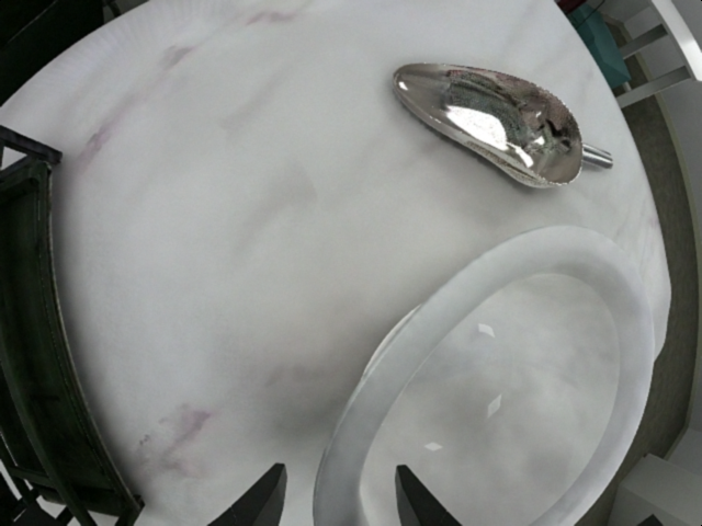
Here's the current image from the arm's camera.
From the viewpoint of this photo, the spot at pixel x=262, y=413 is 204 millimetres away.
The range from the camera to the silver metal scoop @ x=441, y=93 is 229 millimetres.
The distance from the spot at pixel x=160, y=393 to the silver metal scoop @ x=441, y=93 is 344 millimetres.
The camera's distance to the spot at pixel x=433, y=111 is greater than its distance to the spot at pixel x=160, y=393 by 39 millimetres.
